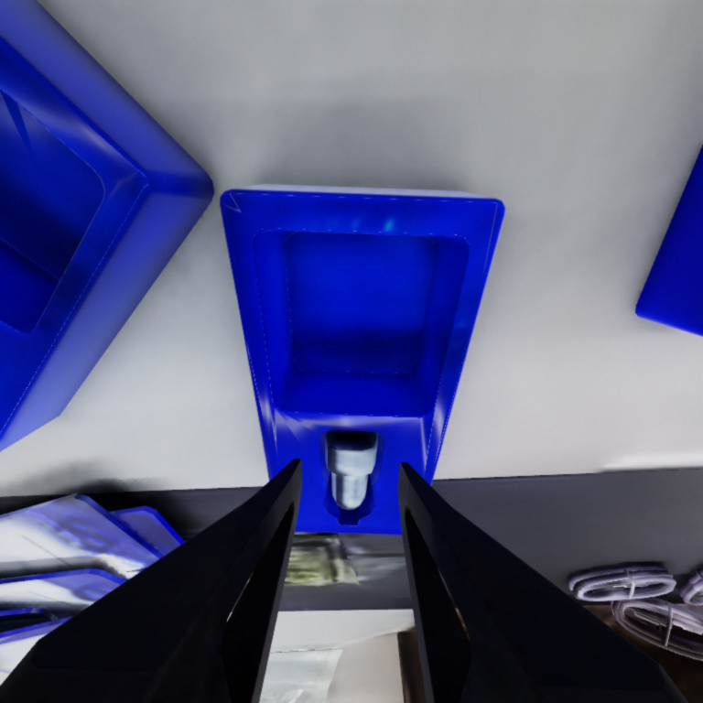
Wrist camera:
At what distance from the camera does the surface at x=148, y=36 appear in centimetres? Reply in plain English.
Answer: 8 cm.
Estimate how far from the lens the white cable seen at x=617, y=587 is. Answer in centimetres. Reply in plain English.
Answer: It's 23 cm away.
Is the surface at x=588, y=579 in front of the surface at x=577, y=427, as seen from the camera? Answer yes or no.
Answer: No.
Find the depth of the surface at x=315, y=23. Answer in centimetres. Reply in plain English.
Answer: 8 cm or so.
I want to know how far the surface at x=22, y=167 is from the camera. Answer in centimetres. Reply in plain English.
Answer: Depth: 9 cm.
Looking at this photo, what's the depth of the surface at x=420, y=490 in centimetres? Reply in plain English.
Answer: About 8 cm.
